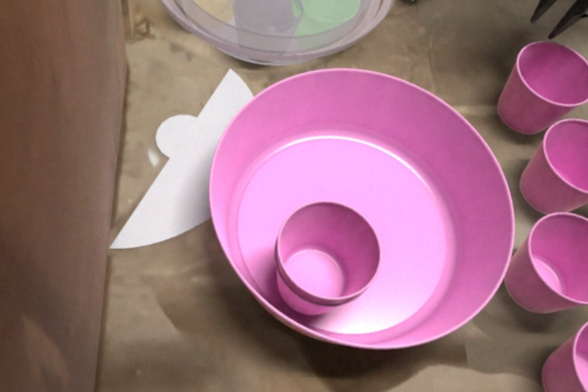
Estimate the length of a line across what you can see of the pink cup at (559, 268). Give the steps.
Real span ≈ 8.1 cm
Opposite edges: (559, 212), (559, 310)
Span in pixels = 310 − 212 = 98 px
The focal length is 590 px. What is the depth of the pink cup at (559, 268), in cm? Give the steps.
Distance = focal length × real span / span in pixels = 590 × 8.1 / 98 = 48.8 cm
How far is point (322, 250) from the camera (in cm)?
51.4
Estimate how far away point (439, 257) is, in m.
0.544
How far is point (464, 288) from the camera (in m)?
0.501
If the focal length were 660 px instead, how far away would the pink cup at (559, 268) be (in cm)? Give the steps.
Distance = focal length × real span / span in pixels = 660 × 8.1 / 98 = 54.6 cm
